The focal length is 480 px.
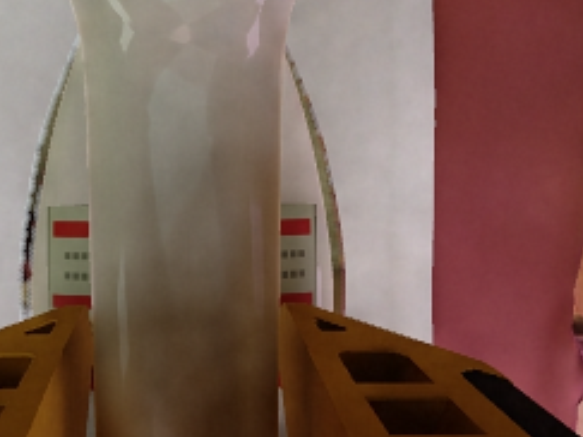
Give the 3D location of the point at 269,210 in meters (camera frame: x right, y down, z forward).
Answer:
(-0.004, -0.001, 0.073)

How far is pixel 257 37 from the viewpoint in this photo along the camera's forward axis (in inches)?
2.67

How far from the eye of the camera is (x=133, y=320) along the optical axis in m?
0.067

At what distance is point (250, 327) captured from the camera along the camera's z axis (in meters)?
0.072

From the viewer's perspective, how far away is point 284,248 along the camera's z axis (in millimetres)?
130

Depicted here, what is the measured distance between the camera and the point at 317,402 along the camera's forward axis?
7.2 centimetres

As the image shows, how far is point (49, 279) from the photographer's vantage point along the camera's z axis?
117 millimetres

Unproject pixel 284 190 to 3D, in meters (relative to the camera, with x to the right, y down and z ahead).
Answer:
(-0.004, -0.008, 0.131)

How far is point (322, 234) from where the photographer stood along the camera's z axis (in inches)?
5.41

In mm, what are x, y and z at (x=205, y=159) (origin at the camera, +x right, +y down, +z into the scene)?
(-13, -8, 67)

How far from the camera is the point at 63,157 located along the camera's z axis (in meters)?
0.117

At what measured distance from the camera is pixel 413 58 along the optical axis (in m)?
0.244
